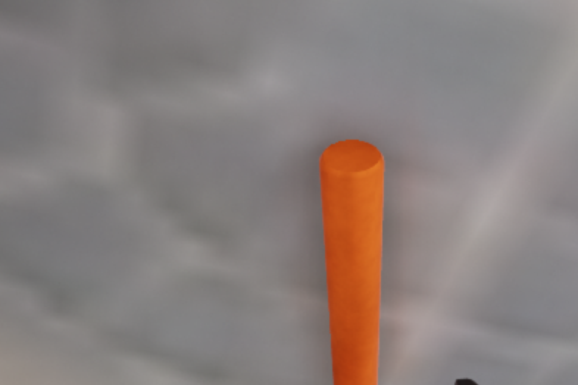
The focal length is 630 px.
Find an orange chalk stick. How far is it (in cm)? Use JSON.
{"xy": [353, 368], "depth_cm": 13.5}
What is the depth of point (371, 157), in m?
0.11
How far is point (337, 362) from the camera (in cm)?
13.6
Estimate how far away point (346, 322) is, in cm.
12.6
